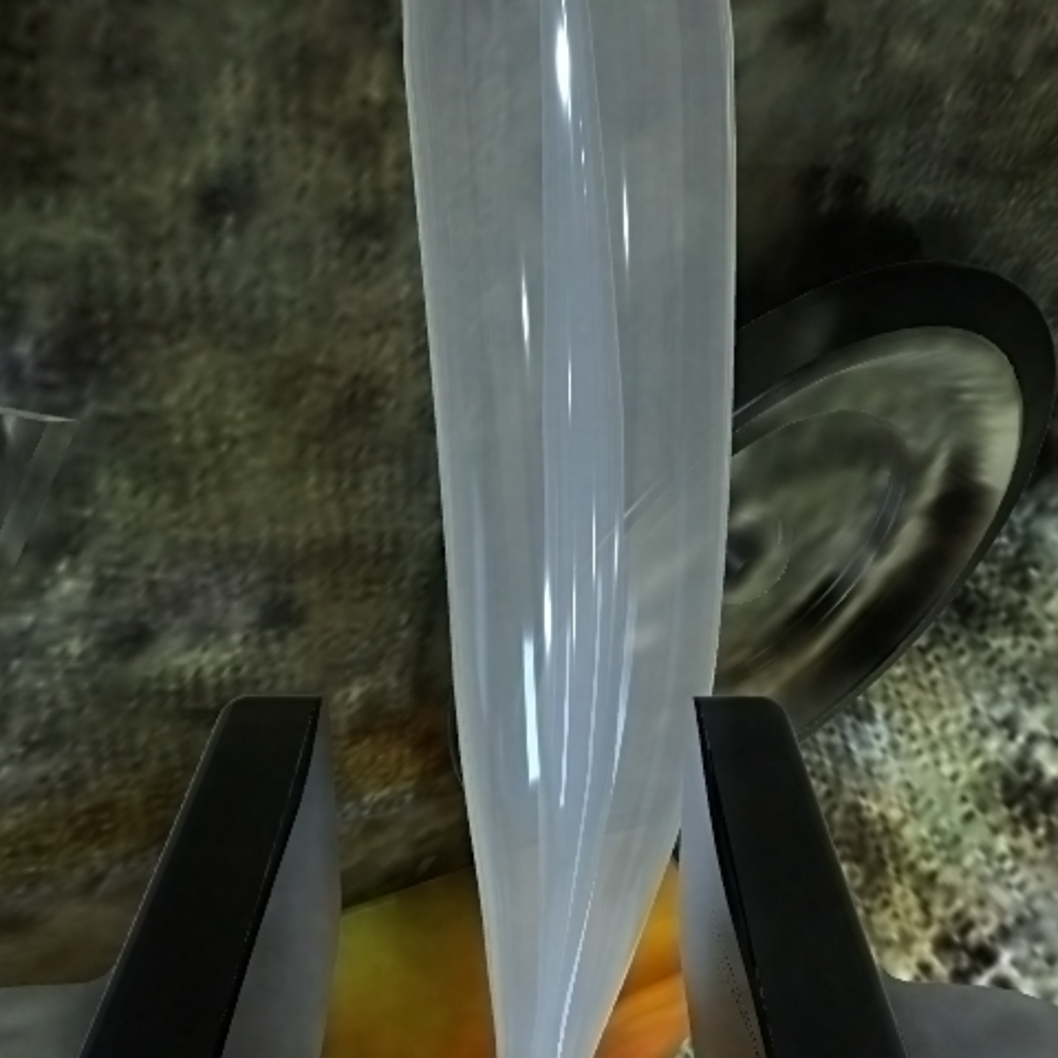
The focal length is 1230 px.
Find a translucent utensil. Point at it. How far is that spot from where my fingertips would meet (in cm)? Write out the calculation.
Where the fingertips would meet: at (506, 805), depth ≈ 9.2 cm
Translucent utensil: at (578, 534), depth ≈ 8.0 cm
Forward = object depth - fingertip depth = 8.0 - 9.2 = -1.2 cm
Right of the fingertips ≈ 0.5 cm
Down from the fingertips ≈ -2.0 cm
Distance = √(forward² + right² + down²) = √((-1.2)² + 0.5² + (-2.0)²) = 2.4 cm
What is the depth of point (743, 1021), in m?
0.06
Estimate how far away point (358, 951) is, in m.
0.15
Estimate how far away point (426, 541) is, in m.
0.12
